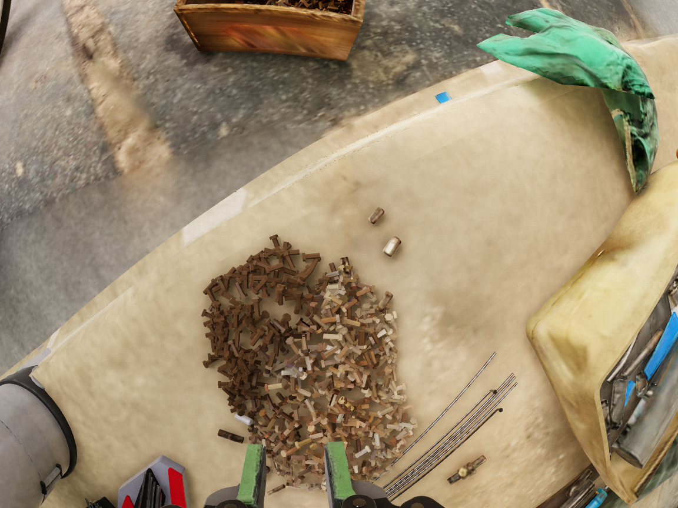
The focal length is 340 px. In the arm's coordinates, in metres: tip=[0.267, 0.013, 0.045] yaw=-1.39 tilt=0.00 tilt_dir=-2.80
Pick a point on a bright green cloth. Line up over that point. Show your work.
Bright green cloth: pixel (577, 56)
Spot straight below the gripper: (294, 385)
Offset right in the picture ≈ 0.244 m
Offset up in the picture ≈ 0.258 m
Picture right, in the arm's axes = (cos(yaw), sin(yaw)) = (cos(-1.39), sin(-1.39)) = (0.180, -0.984)
Picture up, in the arm's axes = (-sin(yaw), cos(yaw)) = (0.984, 0.180)
Move = offset right × picture right + offset up × picture up = 0.244 × (0.180, -0.984) + 0.258 × (0.984, 0.180) = (0.298, -0.194) m
Target = tip + move = (0.267, 0.013) + (0.298, -0.194) = (0.565, -0.181) m
Length of the move = √(0.298² + (-0.194)²) = 0.356 m
Lined up before the move (within 0.02 m)? 0.356 ≥ 0.02, so no
